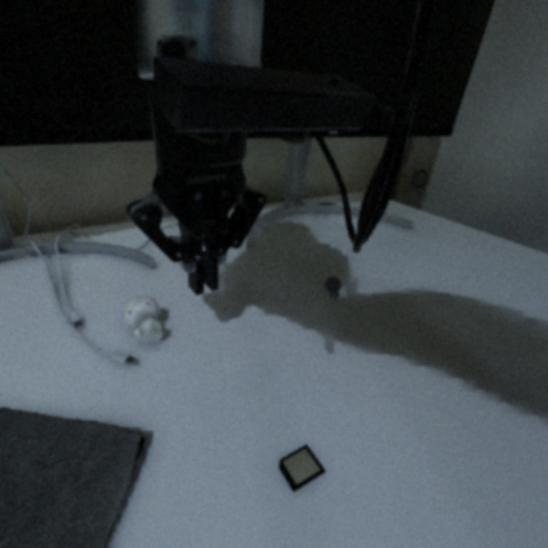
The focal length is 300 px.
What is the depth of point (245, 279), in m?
0.491
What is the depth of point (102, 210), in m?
0.675
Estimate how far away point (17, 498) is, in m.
0.211
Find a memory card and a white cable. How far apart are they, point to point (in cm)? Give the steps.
Memory card: pixel (297, 474), depth ≈ 23.8 cm
White cable: pixel (116, 356), depth ≈ 32.4 cm
Difference across the image ≈ 19.1 cm
Depth difference = 32.4 - 23.8 = 8.6 cm
Distance = sqrt(difference across the image^2 + depth difference^2) = sqrt(19.1^2 + 8.6^2) = 20.9 cm
